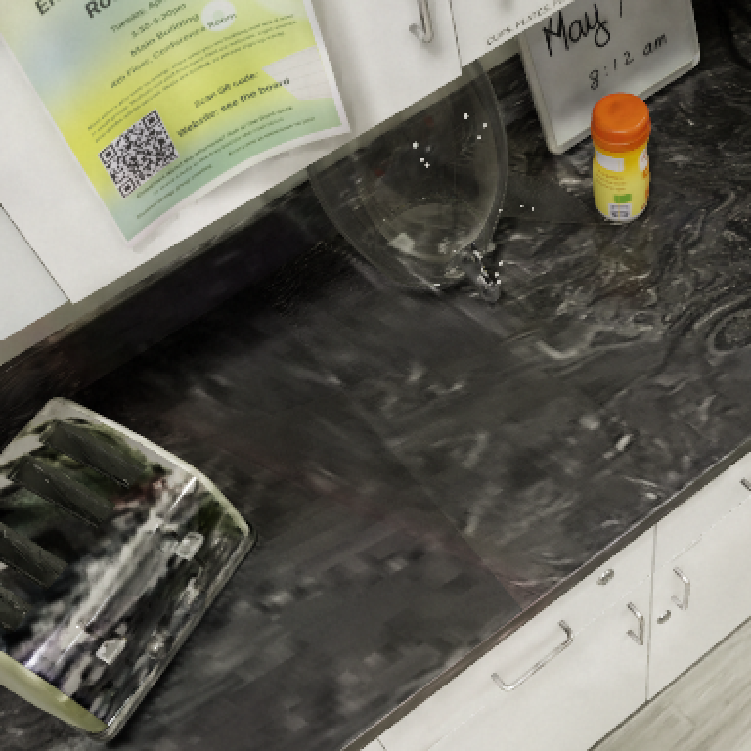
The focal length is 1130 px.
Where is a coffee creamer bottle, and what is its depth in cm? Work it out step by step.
Pixel: (624, 194)
Opposite edges: (593, 180), (648, 180)
Span in the image = 648 - 593 = 55 px
Physical span ≈ 7.1 cm
Depth = focal length * physical span / span in the image = 1130 * 7.1 / 55 = 145.9 cm
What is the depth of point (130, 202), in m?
0.882
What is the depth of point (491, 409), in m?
1.373
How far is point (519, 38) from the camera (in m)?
1.456
